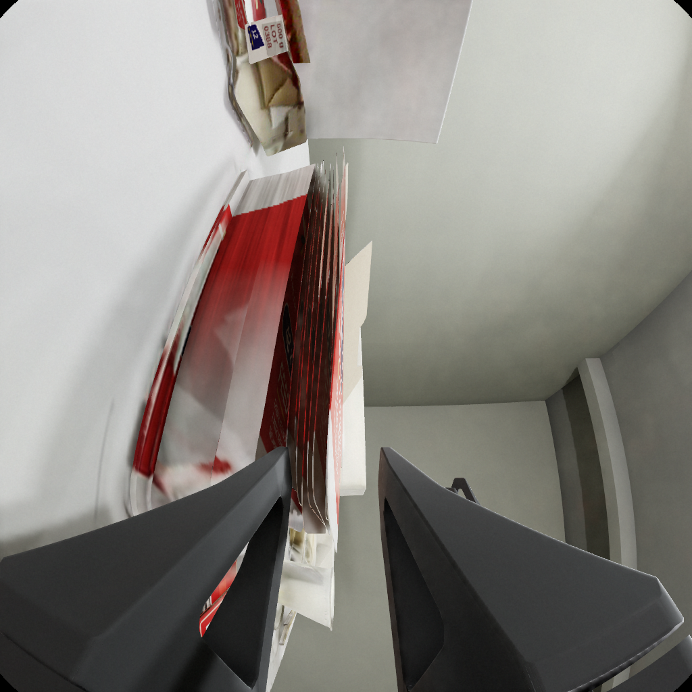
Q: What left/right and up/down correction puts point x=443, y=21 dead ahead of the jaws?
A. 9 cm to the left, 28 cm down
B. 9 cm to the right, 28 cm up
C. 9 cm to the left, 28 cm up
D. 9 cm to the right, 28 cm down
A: B
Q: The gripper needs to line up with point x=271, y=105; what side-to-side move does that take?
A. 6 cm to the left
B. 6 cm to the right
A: A
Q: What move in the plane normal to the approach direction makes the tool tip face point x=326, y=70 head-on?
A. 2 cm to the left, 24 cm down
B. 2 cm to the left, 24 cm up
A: B
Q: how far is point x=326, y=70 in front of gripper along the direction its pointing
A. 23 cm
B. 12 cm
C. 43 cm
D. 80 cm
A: A
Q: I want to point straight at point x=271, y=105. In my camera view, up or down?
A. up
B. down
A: A
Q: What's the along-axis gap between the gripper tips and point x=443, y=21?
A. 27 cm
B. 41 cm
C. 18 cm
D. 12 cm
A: C
